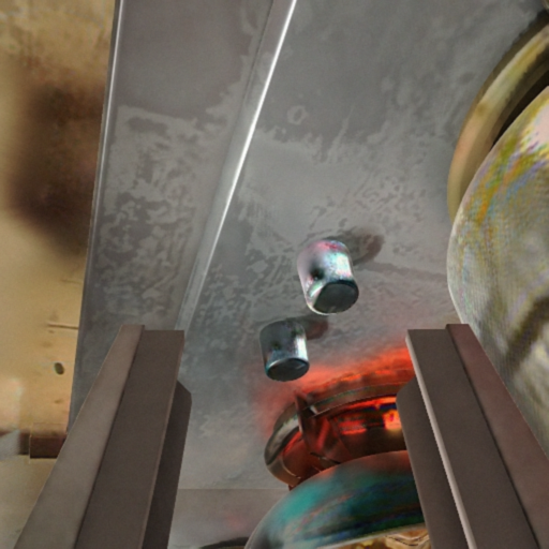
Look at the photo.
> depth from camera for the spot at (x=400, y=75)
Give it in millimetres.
316 millimetres.
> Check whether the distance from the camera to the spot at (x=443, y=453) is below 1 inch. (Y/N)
N.
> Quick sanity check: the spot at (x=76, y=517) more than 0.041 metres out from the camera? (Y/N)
Y.
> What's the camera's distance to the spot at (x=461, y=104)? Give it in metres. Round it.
0.34 metres.
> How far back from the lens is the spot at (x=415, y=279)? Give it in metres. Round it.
0.45 metres.
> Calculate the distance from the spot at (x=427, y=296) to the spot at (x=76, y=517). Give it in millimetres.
426 millimetres.
